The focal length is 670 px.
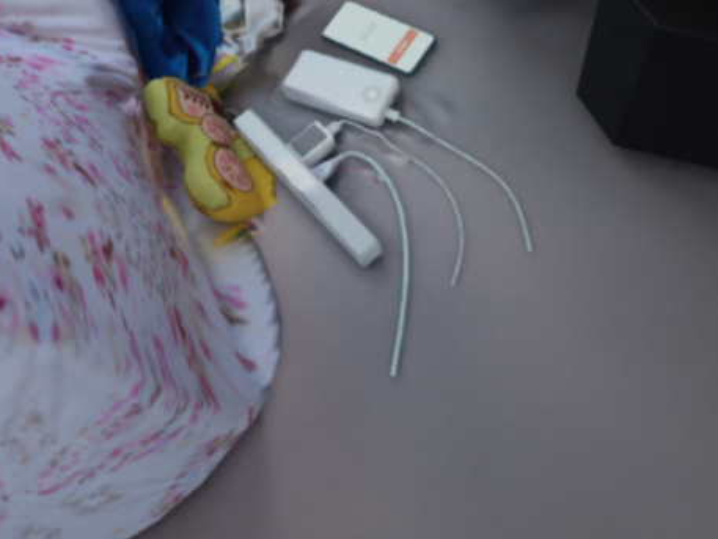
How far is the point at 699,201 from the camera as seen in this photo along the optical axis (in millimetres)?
813

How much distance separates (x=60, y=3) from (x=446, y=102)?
0.49m

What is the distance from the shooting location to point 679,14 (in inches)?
24.79

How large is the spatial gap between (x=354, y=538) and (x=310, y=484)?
0.243ft

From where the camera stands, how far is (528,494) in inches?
28.10

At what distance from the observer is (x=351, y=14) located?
971 millimetres

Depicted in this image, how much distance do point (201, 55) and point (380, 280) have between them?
1.299 ft

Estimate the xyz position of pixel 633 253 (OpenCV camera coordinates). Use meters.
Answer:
(0.323, -0.018, 0.790)

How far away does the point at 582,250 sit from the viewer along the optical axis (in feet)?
2.63

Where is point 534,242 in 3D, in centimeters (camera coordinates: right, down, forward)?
(21.3, -3.2, 81.4)

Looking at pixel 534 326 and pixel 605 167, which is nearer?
pixel 534 326

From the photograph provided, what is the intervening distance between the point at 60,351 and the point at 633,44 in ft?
1.98

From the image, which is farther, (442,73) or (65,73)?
(442,73)

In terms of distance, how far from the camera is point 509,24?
37.31 inches

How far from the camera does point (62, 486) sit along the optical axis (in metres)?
0.57

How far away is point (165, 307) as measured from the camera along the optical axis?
0.67 m

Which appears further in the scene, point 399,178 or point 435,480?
point 399,178
